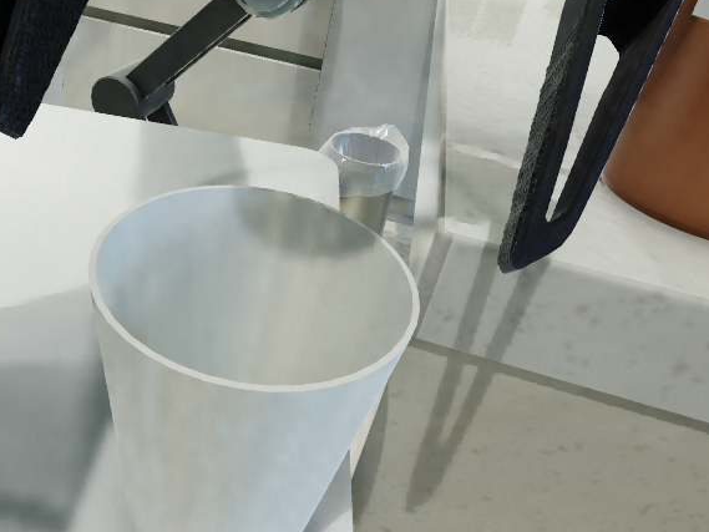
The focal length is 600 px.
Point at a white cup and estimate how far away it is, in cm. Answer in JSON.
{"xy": [239, 349], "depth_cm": 19.5}
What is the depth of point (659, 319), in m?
0.156
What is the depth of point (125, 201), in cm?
33.0
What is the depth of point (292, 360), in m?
0.190
